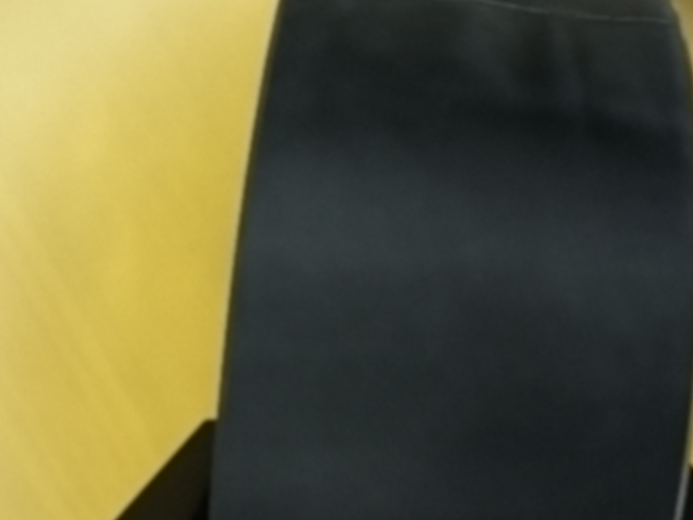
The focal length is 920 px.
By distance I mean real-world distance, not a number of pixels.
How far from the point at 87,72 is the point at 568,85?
0.18 meters

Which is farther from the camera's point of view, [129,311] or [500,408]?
[129,311]

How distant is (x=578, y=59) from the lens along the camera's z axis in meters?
0.10

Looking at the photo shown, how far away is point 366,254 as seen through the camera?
0.09m

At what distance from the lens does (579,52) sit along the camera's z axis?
4.07 inches

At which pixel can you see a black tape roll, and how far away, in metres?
(420, 144), 0.097 metres

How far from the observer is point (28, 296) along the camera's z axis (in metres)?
0.25

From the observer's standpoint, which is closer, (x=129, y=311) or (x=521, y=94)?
(x=521, y=94)

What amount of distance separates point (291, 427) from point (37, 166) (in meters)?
0.18

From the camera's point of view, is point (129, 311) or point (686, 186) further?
point (129, 311)

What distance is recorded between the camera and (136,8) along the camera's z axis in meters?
0.25

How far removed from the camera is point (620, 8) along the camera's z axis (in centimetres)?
11.1

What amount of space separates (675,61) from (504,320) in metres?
0.04

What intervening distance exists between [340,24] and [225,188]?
149 mm

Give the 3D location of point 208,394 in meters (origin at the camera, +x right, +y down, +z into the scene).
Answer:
(-0.037, 0.036, 0.250)

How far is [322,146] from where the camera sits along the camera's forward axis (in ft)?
0.32

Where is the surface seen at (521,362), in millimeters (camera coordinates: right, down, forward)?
(18, 10, 92)

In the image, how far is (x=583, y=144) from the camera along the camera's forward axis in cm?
9.8
